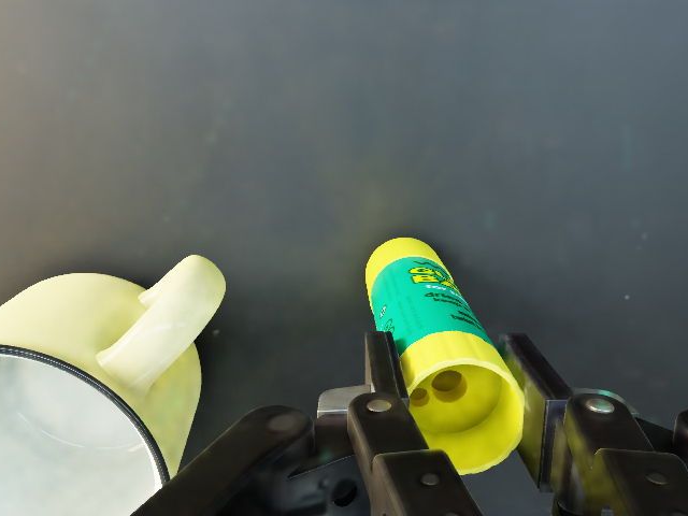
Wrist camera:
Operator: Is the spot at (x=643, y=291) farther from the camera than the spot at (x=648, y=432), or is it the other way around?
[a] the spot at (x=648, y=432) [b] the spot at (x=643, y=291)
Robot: b
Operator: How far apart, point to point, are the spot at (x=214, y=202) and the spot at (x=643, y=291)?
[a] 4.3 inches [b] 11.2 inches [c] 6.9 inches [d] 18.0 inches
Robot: c
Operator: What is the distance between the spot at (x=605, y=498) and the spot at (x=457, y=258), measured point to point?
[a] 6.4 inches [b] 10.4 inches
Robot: a
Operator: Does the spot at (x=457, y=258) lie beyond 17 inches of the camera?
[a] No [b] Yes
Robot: a
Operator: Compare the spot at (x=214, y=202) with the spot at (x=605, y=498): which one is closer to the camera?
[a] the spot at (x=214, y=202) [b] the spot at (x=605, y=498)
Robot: b
